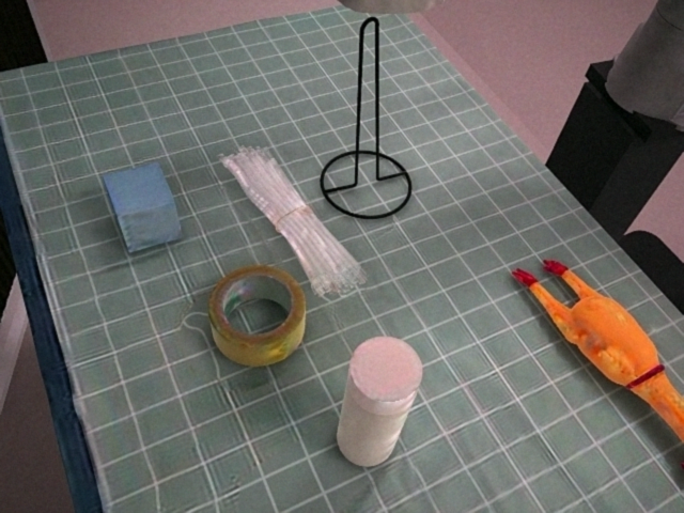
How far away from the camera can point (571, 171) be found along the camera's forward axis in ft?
3.673

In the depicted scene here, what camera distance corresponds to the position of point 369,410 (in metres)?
0.506

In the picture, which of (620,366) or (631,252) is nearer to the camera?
(620,366)

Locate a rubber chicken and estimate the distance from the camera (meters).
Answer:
[597, 325], 0.678 meters

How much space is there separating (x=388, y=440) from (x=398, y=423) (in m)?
0.038

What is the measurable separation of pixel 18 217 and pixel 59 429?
0.297 metres

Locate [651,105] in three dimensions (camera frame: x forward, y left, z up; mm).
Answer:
(943, -475, 232)

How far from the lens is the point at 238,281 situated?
2.246 feet

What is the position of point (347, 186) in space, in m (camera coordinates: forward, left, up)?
(0.837, -0.008, 0.096)

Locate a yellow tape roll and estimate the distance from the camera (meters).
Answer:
(244,291), 0.707 meters

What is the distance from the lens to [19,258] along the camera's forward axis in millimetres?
738

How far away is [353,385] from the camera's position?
0.499 meters

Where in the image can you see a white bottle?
[370, 430]

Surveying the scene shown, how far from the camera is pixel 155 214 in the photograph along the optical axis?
72.0 cm

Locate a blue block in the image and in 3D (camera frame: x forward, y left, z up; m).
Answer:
[149,220], at (0.724, 0.228, 0.042)

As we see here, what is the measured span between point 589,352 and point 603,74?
54.3cm

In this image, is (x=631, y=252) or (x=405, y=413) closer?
(x=405, y=413)

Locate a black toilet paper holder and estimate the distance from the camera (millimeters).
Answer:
(361, 52), 684 millimeters

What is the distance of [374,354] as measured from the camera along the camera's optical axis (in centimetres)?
51.0

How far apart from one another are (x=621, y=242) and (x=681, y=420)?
3.322 ft

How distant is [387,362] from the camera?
50.7 centimetres
